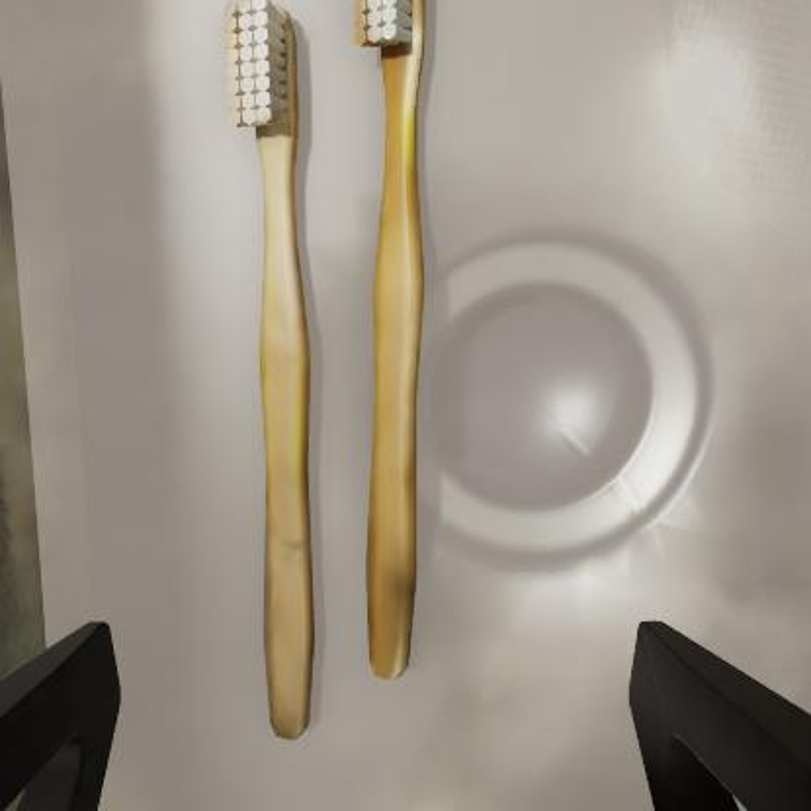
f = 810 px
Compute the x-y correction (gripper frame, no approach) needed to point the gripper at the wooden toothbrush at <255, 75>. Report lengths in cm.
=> left by 2.7 centimeters / up by 7.1 centimeters
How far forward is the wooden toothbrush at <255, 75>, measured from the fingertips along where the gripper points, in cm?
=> approx. 11.1 centimeters
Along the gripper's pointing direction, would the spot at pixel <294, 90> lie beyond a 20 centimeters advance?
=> no
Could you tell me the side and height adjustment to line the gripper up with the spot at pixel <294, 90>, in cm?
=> left by 1.9 centimeters / up by 6.7 centimeters
